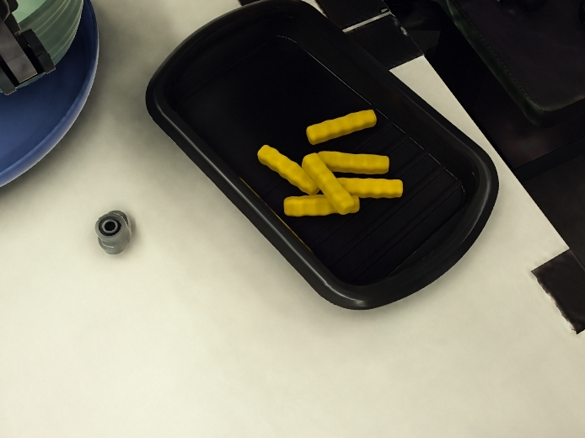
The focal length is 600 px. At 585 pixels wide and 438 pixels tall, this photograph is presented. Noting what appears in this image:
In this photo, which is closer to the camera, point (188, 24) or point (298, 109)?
point (298, 109)

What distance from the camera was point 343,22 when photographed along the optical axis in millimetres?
494

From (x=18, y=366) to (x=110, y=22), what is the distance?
28.4cm

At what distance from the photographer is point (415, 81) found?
46.8cm

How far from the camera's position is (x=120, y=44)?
1.611 feet

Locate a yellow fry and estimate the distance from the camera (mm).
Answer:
(352, 164), 423 mm

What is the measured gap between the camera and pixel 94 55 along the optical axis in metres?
0.44

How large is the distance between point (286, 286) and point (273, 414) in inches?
3.27

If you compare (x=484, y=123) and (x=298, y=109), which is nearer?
(x=298, y=109)

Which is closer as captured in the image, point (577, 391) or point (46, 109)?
point (577, 391)

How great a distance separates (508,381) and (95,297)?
0.899 feet

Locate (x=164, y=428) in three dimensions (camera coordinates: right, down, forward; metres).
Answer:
(-0.078, 0.129, 0.367)

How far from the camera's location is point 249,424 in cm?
36.6

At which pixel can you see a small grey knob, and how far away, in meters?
[108, 231], 0.403 meters

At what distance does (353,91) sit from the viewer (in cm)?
46.3

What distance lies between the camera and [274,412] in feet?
1.21

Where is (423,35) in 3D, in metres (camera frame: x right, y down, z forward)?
(0.320, -0.447, 1.459)

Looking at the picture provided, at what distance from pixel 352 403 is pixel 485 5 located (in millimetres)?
387

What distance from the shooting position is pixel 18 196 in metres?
0.44
